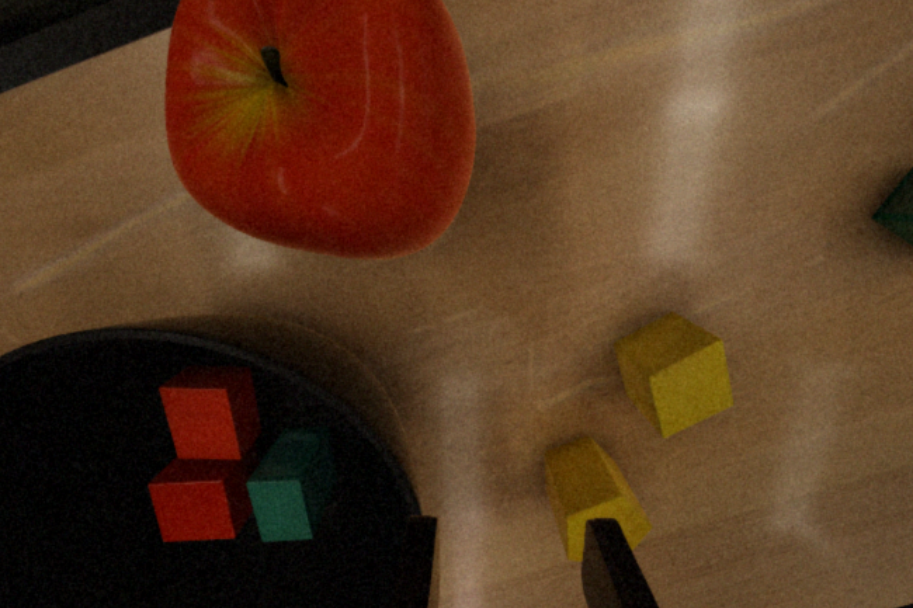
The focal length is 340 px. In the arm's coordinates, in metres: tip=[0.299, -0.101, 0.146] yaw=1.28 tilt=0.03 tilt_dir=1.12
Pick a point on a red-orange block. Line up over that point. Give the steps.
Red-orange block: at (204, 396)
Spot straight below the gripper: (481, 366)
Error right in the image ≈ -0.123 m
Error up in the image ≈ 0.002 m
Image right, in the arm's axes = (cos(yaw), sin(yaw)) = (cos(1.28), sin(1.28)) = (0.287, 0.958)
Image up, in the arm's axes = (-sin(yaw), cos(yaw)) = (-0.958, 0.287)
Move = error right · image right + error up · image up = -0.123 · (0.287, 0.958) + 0.002 · (-0.958, 0.287) = (-0.037, -0.117) m
Goal = tip + move = (0.299, -0.101) + (-0.037, -0.117) = (0.262, -0.218) m
Distance to move = √((-0.037)² + (-0.117)²) = 0.123 m
Lined up before moving (within 0.02 m)? 0.123 ≥ 0.02, so no
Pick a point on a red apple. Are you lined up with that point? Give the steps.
Red apple: at (305, 21)
Spot straight below the gripper: (481, 366)
Error right in the image ≈ -0.042 m
Error up in the image ≈ 0.121 m
Image right, in the arm's axes = (cos(yaw), sin(yaw)) = (cos(1.28), sin(1.28)) = (0.287, 0.958)
Image up, in the arm's axes = (-sin(yaw), cos(yaw)) = (-0.958, 0.287)
Move = error right · image right + error up · image up = -0.042 · (0.287, 0.958) + 0.121 · (-0.958, 0.287) = (-0.128, -0.006) m
Goal = tip + move = (0.299, -0.101) + (-0.128, -0.006) = (0.171, -0.107) m
Distance to move = √((-0.128)² + (-0.006)²) = 0.128 m
Lined up (within 0.02 m)? 0.128 ≥ 0.02, so no
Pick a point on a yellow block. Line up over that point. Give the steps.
Yellow block: at (677, 360)
Spot straight below the gripper: (481, 366)
Error right in the image ≈ 0.078 m
Error up in the image ≈ 0.020 m
Image right, in the arm's axes = (cos(yaw), sin(yaw)) = (cos(1.28), sin(1.28)) = (0.287, 0.958)
Image up, in the arm's axes = (-sin(yaw), cos(yaw)) = (-0.958, 0.287)
Move = error right · image right + error up · image up = 0.078 · (0.287, 0.958) + 0.020 · (-0.958, 0.287) = (0.003, 0.080) m
Goal = tip + move = (0.299, -0.101) + (0.003, 0.080) = (0.302, -0.021) m
Distance to move = √(0.003² + 0.080²) = 0.080 m
Lined up before moving (within 0.02 m)? 0.080 ≥ 0.02, so no
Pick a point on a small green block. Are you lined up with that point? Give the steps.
Small green block: at (297, 511)
Spot straight below the gripper: (481, 366)
Error right in the image ≈ -0.083 m
Error up in the image ≈ -0.047 m
Image right, in the arm's axes = (cos(yaw), sin(yaw)) = (cos(1.28), sin(1.28)) = (0.287, 0.958)
Image up, in the arm's axes = (-sin(yaw), cos(yaw)) = (-0.958, 0.287)
Move = error right · image right + error up · image up = -0.083 · (0.287, 0.958) + (-0.047) · (-0.958, 0.287) = (0.021, -0.093) m
Goal = tip + move = (0.299, -0.101) + (0.021, -0.093) = (0.320, -0.194) m
Distance to move = √(0.021² + (-0.093)²) = 0.095 m
Lined up (within 0.02 m)? 0.095 ≥ 0.02, so no
